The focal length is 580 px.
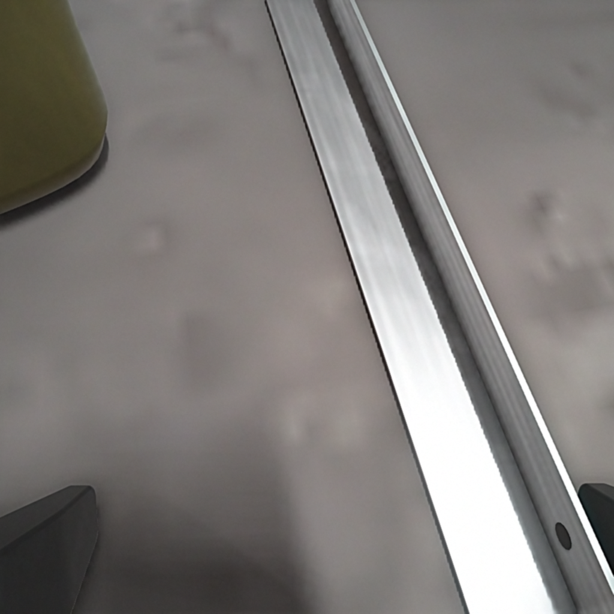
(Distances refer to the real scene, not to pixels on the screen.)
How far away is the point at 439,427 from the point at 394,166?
7.0 cm

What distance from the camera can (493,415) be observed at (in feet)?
0.39

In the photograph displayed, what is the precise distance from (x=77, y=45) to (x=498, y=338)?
107 millimetres

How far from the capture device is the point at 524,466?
109mm

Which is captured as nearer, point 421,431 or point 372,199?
point 421,431

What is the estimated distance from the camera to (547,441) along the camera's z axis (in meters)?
0.10

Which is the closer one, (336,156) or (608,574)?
(608,574)

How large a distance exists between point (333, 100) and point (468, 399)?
3.61 inches

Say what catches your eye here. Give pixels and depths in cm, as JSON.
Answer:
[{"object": "silver metal angle strip", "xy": [454, 402], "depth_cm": 11.9}]

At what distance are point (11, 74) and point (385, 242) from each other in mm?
86

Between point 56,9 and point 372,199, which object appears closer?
point 56,9

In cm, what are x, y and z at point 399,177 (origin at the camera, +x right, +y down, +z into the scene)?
(2.4, -3.3, 14.7)

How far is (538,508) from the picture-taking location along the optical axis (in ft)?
0.35

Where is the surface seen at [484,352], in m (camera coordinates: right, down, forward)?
(0.036, 0.009, 0.117)

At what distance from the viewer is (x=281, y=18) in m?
0.18

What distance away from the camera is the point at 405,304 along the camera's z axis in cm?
13.0

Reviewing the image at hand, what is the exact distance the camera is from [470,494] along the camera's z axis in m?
0.11

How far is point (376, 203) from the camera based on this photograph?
0.472 feet
